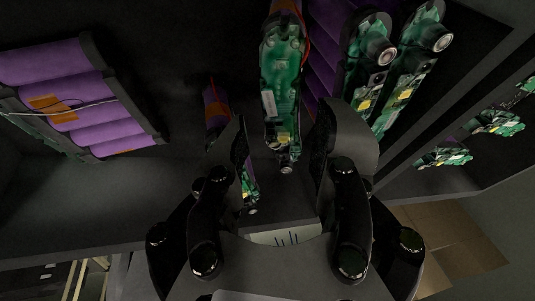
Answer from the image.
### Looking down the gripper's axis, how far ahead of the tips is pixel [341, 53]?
Approx. 1.2in

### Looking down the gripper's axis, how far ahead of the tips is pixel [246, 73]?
Approx. 3.4in

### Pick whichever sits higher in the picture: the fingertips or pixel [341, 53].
Pixel [341, 53]

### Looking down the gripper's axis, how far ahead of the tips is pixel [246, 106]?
Approx. 3.4in

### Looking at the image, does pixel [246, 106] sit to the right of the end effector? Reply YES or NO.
NO

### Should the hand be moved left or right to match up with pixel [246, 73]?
Left

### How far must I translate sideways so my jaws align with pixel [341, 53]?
1.4in right

